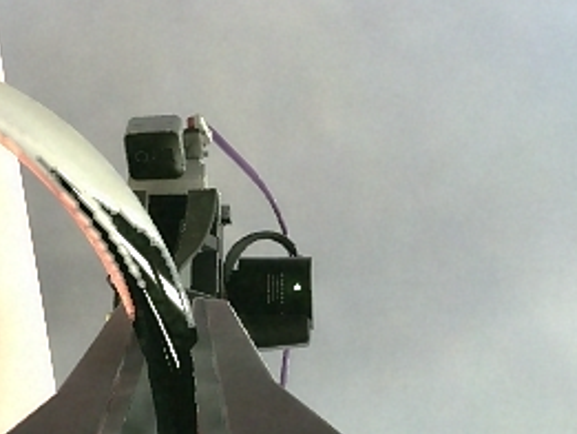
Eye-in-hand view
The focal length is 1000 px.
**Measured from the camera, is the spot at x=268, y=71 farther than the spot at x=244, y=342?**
Yep.

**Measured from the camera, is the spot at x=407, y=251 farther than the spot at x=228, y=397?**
Yep.

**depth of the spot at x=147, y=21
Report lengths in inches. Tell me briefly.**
Around 40.4 inches.

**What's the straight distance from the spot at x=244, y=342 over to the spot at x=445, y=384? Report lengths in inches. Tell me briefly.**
Roughly 36.4 inches.

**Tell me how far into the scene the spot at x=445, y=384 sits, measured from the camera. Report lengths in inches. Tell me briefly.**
The spot at x=445, y=384 sits about 40.1 inches away.

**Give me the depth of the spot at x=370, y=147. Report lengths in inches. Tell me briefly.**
Roughly 40.0 inches.

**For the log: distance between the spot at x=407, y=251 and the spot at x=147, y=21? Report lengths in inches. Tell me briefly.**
About 14.1 inches, straight-line.

